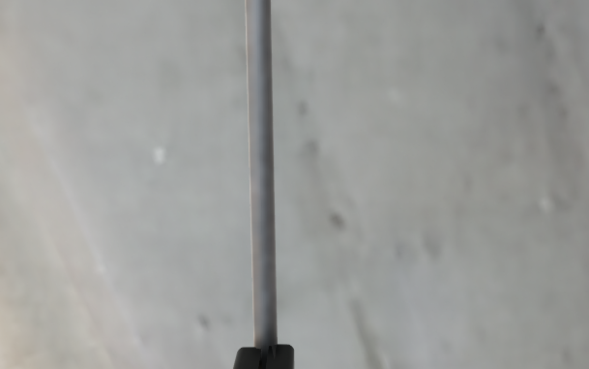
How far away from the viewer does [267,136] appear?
5.83 inches

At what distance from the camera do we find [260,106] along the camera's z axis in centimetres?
14.6

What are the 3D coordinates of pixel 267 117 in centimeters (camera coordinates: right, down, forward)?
(-0.7, -1.7, 14.7)

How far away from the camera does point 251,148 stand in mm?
149

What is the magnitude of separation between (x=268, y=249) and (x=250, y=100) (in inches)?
1.50

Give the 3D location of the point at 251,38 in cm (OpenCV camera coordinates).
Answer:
(-1.0, -3.6, 14.4)

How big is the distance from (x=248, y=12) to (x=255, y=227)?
53 millimetres

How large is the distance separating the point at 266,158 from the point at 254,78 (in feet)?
0.065

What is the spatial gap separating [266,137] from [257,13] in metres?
0.030

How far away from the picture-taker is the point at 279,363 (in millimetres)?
146

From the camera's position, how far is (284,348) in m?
0.154

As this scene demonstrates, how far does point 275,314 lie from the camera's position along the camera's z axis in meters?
0.156

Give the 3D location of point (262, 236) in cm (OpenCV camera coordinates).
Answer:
(-0.8, 1.3, 15.1)

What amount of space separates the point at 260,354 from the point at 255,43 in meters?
0.079

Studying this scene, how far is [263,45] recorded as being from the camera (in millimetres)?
145

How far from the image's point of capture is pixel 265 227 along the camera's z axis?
0.495 feet

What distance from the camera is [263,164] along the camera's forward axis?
149 mm

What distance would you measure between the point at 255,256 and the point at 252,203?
14mm
